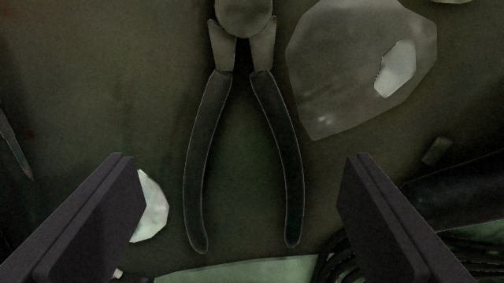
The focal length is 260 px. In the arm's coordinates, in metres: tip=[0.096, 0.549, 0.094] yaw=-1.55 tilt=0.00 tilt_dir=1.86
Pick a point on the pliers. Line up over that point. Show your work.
Pliers: pixel (226, 31)
Spot straight below the gripper: (245, 109)
Error right in the picture ≈ -0.008 m
Error up in the picture ≈ 0.042 m
Picture right, in the arm's axes = (cos(yaw), sin(yaw)) = (cos(-1.55), sin(-1.55)) = (0.021, -1.000)
Picture up, in the arm's axes = (-sin(yaw), cos(yaw)) = (1.000, 0.021)
Move = error right * picture right + error up * picture up = -0.008 * (0.021, -1.000) + 0.042 * (1.000, 0.021) = (0.042, 0.009) m
Target = tip + move = (0.096, 0.549) + (0.042, 0.009) = (0.138, 0.558) m
Distance to move = sqrt(0.042^2 + 0.009^2) = 0.043 m
Lined up already (within 0.02 m)? 0.043 >= 0.02, so no
